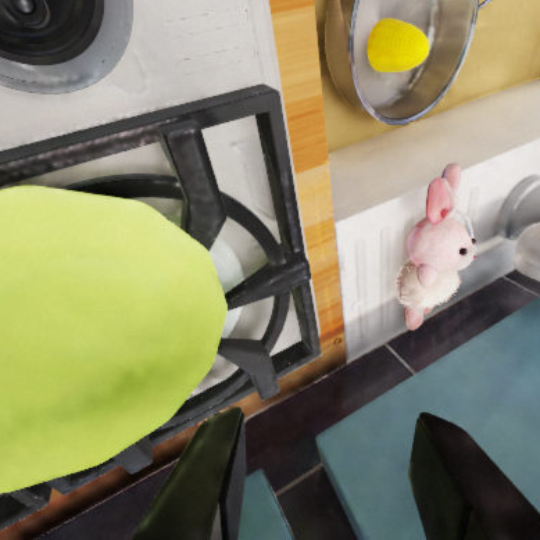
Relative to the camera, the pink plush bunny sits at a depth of 183 mm.
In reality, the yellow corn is 40 mm wide.
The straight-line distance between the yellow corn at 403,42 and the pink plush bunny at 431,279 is 149 mm.
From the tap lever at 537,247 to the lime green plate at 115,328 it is 221 mm.
